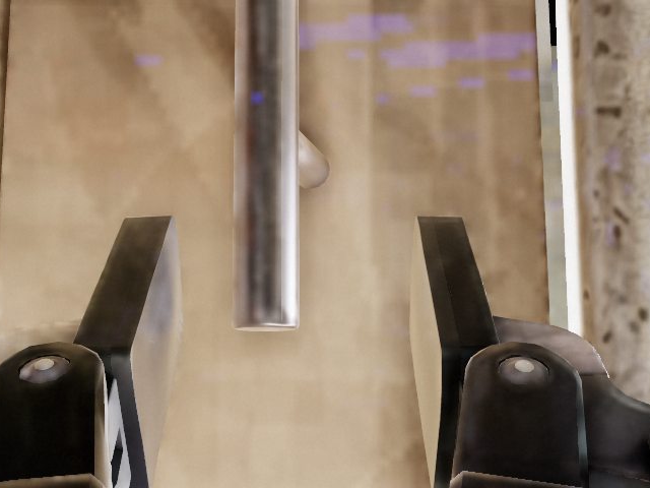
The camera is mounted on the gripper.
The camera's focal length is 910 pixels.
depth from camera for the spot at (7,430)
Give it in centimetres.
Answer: about 8.5 cm
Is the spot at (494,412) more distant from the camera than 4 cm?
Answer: yes
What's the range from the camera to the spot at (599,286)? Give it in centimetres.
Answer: about 14.7 cm
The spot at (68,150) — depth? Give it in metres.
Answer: about 0.215 m
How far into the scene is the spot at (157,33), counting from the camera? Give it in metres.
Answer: about 0.214 m
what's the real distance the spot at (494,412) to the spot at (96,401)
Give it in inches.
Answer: about 1.5 in
